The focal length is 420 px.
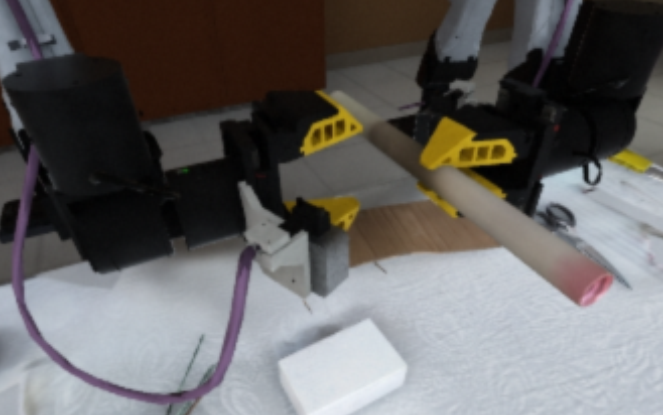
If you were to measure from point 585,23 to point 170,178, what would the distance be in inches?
13.86

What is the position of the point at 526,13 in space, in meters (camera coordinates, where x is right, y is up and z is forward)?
(0.193, 0.190, 0.438)

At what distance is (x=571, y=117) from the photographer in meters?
0.35

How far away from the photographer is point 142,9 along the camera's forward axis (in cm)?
161.6

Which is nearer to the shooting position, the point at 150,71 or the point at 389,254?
the point at 389,254

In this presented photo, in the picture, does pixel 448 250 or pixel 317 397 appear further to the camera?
pixel 448 250

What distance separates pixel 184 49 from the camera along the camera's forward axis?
1742 millimetres

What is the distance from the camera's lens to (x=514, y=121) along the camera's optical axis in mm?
326

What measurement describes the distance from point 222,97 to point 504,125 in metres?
1.77

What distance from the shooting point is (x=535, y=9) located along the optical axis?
426 millimetres

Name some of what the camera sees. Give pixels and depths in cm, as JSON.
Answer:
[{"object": "scissors", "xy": [573, 232], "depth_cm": 54.9}, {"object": "beige roll", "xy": [561, 268], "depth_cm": 22.5}, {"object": "white block", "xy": [343, 371], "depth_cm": 34.3}]

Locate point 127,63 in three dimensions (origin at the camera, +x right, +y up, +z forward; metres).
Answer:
(-0.794, 0.551, 1.677)

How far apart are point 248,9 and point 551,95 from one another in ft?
5.34

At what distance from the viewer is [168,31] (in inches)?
66.41

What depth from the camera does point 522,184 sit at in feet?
1.10

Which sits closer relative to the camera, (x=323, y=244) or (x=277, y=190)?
(x=323, y=244)

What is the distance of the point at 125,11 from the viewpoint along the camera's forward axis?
1.60m

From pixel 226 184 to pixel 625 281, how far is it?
1.522ft
